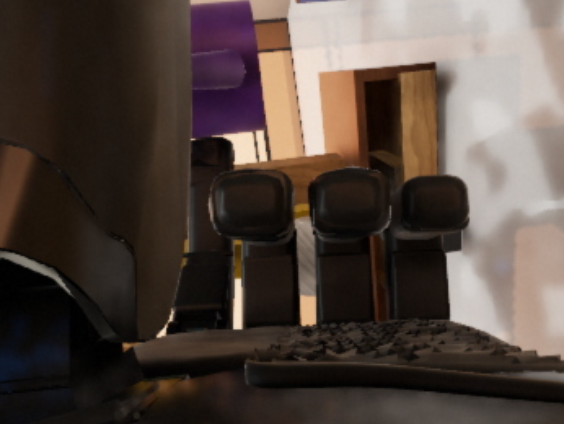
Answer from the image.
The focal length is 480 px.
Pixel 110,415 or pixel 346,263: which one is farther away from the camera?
pixel 346,263
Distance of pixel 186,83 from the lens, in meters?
0.078
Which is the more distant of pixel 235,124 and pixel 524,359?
pixel 235,124
